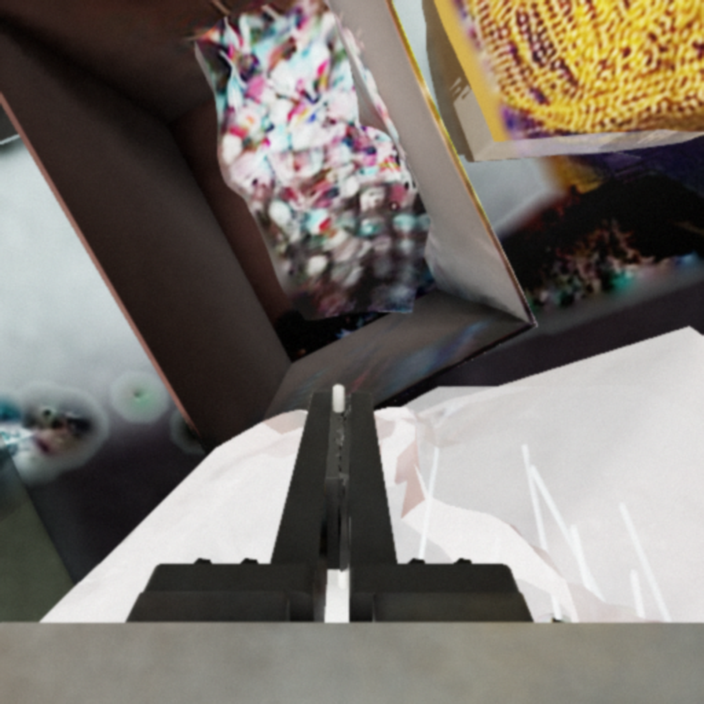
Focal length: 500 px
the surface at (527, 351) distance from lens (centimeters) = 90.7
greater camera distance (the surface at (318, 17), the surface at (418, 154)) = surface at (318, 17)
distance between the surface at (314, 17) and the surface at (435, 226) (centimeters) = 29.3
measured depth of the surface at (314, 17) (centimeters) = 61.3
